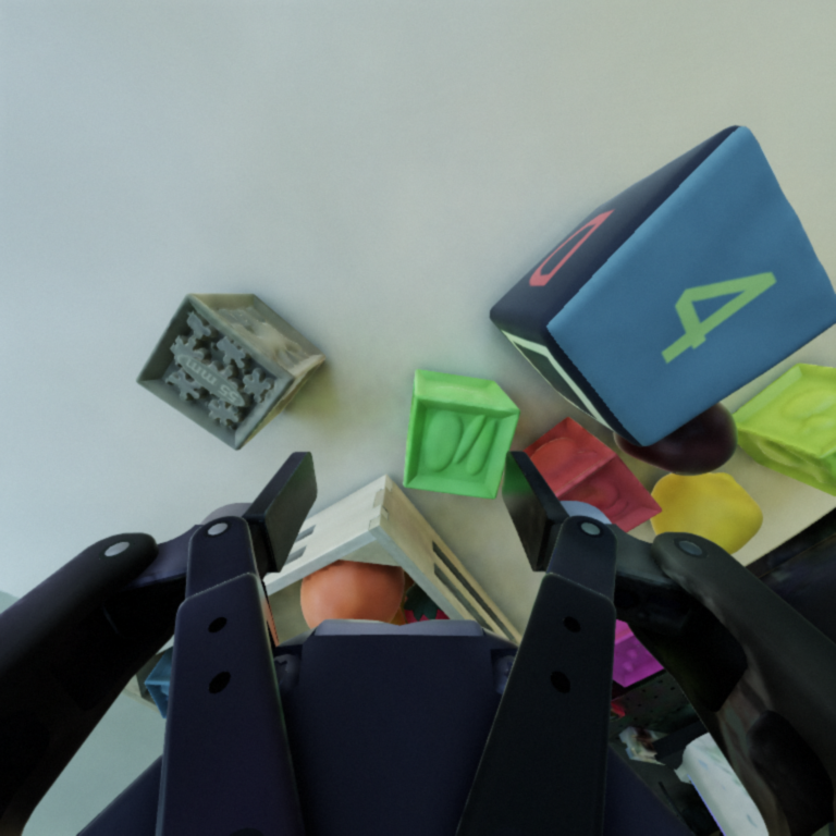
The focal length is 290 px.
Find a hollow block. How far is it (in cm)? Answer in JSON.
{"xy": [234, 339], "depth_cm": 13.2}
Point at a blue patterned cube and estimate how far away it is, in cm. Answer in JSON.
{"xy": [668, 285], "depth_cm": 9.6}
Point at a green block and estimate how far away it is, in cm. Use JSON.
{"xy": [454, 443], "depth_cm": 15.3}
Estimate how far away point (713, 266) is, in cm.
9.4
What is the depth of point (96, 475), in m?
0.222
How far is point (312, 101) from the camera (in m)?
0.141
